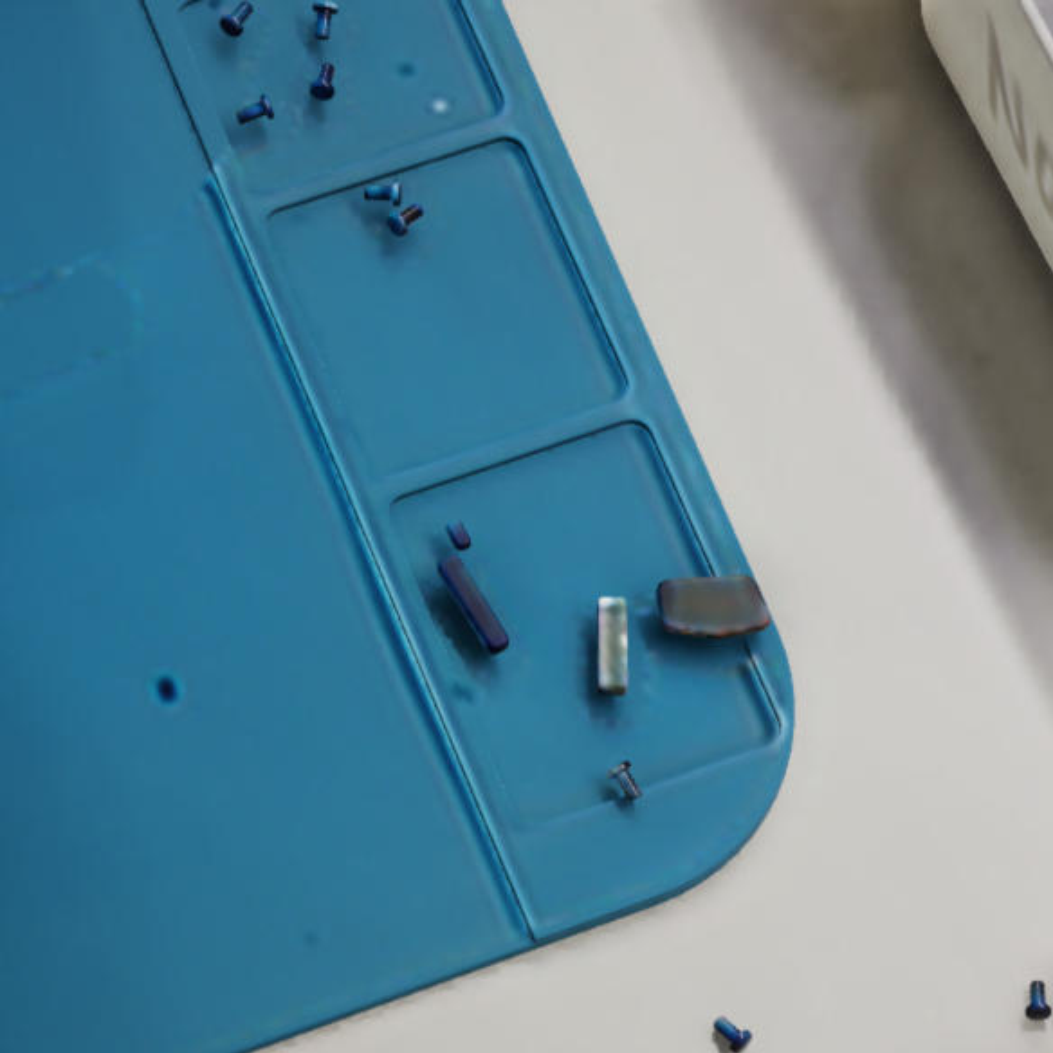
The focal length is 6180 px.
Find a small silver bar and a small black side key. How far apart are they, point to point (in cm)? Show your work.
Small silver bar: at (606, 613), depth ≈ 57.6 cm
Small black side key: at (494, 642), depth ≈ 57.3 cm
Difference in the image plane ≈ 1.1 cm
Depth difference = 57.6 - 57.3 = 0.3 cm
Distance = √(difference in the image plane² + depth difference²) = √(1.1² + 0.3²) = 1.1 cm
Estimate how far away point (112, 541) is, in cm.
57.7
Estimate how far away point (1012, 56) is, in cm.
57.9
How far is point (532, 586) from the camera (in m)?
0.58
